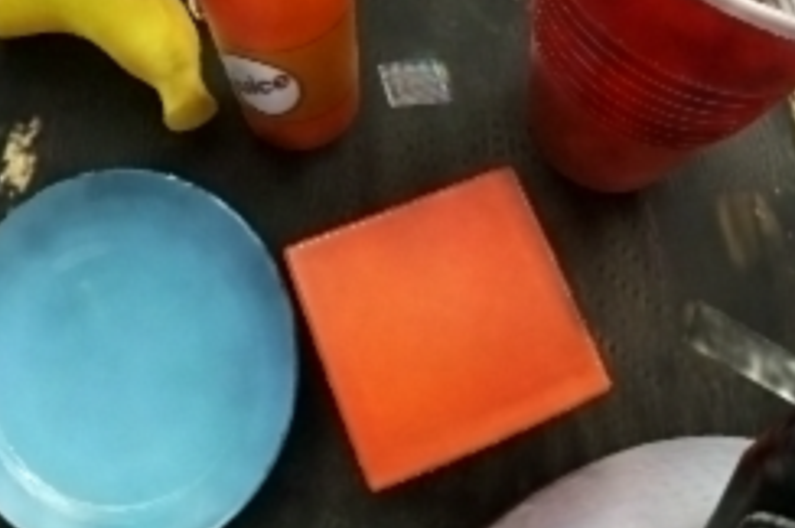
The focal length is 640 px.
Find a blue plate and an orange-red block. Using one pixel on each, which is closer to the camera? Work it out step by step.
Blue plate: at (171, 422), depth ≈ 14.6 cm
Orange-red block: at (474, 366), depth ≈ 10.9 cm
Compare the depths: 10.9 < 14.6
Closer: orange-red block
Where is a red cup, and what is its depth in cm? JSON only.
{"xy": [695, 50], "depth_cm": 8.8}
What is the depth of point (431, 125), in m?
0.176
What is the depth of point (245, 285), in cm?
15.3
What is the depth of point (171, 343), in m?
0.152
